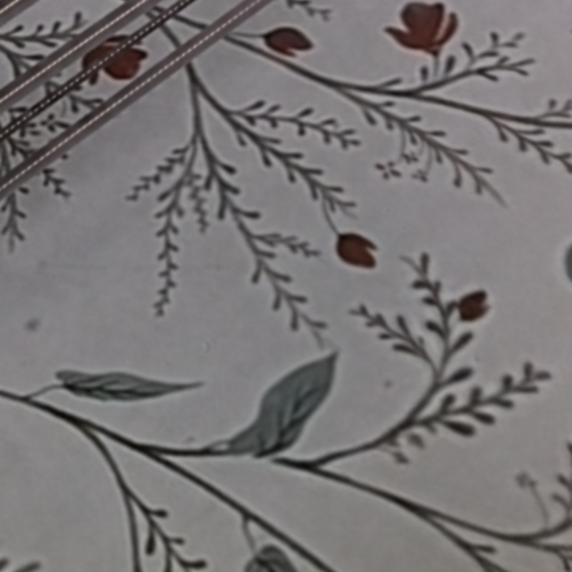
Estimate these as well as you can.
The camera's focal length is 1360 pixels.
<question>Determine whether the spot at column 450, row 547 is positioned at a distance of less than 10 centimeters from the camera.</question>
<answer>Nope</answer>
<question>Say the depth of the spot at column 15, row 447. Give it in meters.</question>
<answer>Maybe 0.272 meters.</answer>
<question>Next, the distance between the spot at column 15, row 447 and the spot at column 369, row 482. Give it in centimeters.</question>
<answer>Approximately 7.1 centimeters.</answer>
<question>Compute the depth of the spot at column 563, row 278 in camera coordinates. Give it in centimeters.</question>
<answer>28.4 centimeters from the camera.</answer>
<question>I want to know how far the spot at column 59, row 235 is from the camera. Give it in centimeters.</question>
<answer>Close to 29.8 centimeters.</answer>
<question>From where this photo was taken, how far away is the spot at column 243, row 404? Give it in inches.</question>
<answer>Somewhere near 10.8 inches.</answer>
